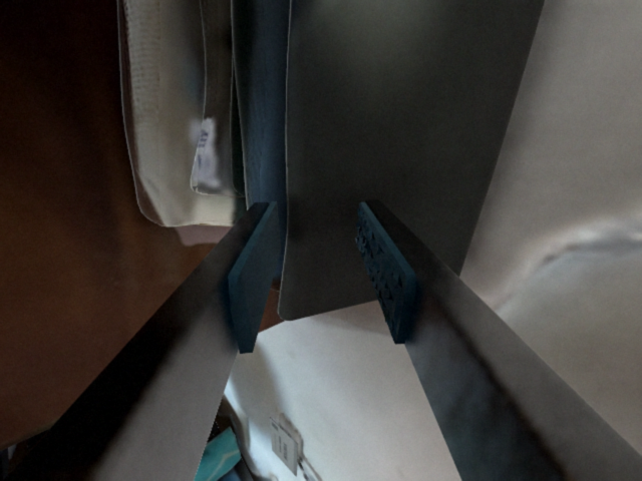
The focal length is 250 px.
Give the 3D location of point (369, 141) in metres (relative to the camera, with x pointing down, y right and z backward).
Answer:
(-0.042, 0.021, -0.105)

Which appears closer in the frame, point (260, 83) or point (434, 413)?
point (434, 413)

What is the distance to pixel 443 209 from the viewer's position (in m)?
0.148

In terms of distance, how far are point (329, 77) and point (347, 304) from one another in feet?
0.347

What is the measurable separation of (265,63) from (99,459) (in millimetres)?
119

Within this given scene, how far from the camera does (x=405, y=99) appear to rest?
107 mm

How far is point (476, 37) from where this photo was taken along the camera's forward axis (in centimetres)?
11.6

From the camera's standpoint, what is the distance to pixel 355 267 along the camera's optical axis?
129mm

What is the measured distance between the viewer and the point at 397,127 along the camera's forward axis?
11.0 centimetres

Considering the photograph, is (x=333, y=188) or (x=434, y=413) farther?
(x=333, y=188)

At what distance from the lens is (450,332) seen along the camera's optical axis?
3.5 cm

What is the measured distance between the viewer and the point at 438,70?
111 millimetres

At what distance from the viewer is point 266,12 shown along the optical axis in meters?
0.095

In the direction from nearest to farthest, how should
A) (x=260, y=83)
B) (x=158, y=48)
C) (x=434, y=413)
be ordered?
(x=434, y=413) → (x=260, y=83) → (x=158, y=48)

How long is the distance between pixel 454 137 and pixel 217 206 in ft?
0.487

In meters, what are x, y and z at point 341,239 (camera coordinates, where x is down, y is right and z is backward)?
(0.000, 0.010, -0.118)

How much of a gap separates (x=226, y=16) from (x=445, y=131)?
0.408ft
